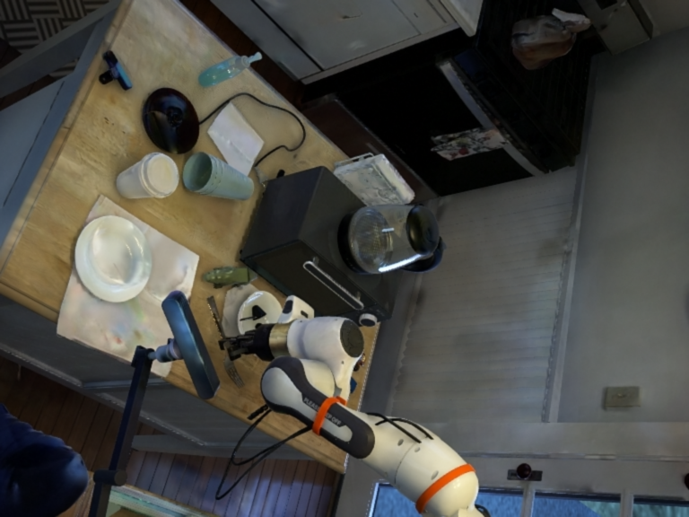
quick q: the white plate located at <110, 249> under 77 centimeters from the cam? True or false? false
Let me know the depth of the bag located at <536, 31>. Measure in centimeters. 294 centimeters
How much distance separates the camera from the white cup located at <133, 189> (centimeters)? 166 centimeters
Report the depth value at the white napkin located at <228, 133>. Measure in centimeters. 194 centimeters
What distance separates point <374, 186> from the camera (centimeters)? 217 centimeters
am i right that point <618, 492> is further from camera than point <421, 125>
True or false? false
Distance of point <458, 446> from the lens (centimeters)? 311 centimeters
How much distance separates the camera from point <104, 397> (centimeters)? 212 centimeters
